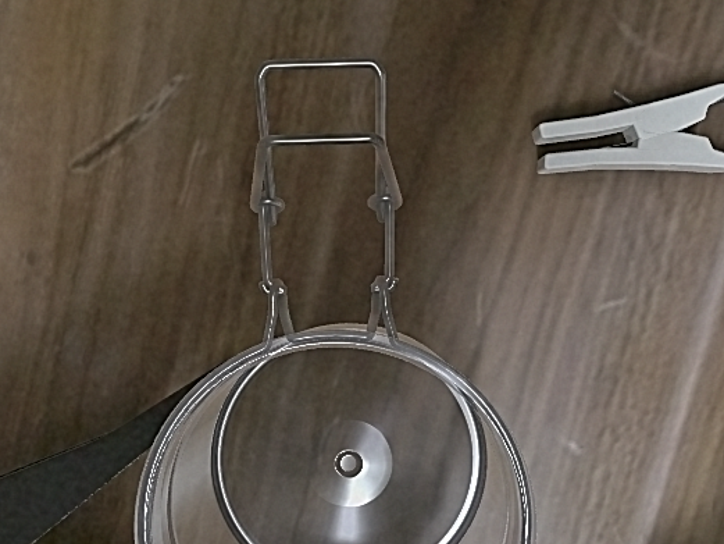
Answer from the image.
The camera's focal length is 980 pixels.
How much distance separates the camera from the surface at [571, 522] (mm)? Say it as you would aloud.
Two hundred sixty-nine millimetres
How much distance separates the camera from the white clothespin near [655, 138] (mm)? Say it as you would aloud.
Two hundred fifty-nine millimetres
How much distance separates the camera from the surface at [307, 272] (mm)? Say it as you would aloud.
Two hundred seventy millimetres
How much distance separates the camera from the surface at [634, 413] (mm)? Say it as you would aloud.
Two hundred sixty-nine millimetres
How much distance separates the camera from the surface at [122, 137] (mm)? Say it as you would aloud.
Two hundred seventy millimetres
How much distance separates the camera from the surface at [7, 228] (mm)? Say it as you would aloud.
Two hundred seventy millimetres
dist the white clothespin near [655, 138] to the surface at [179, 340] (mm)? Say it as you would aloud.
One hundred thirty-seven millimetres
